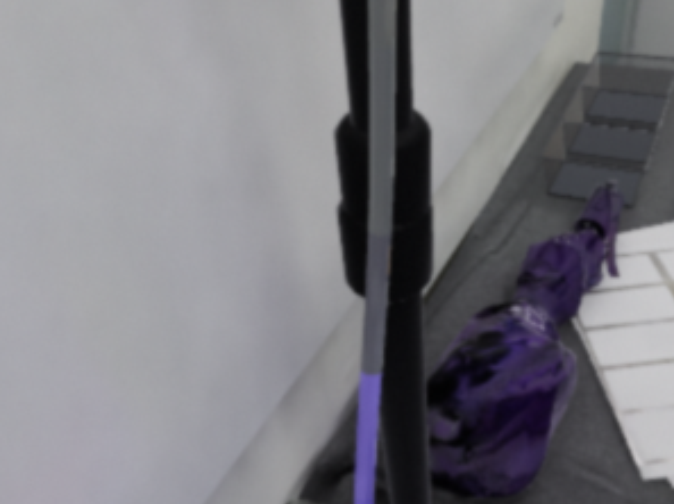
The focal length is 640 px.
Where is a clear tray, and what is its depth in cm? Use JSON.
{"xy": [613, 148], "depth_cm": 80.8}
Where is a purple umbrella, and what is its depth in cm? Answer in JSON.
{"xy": [491, 448], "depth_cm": 45.9}
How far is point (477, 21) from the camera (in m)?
0.56
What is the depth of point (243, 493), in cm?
42.7
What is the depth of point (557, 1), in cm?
78.6
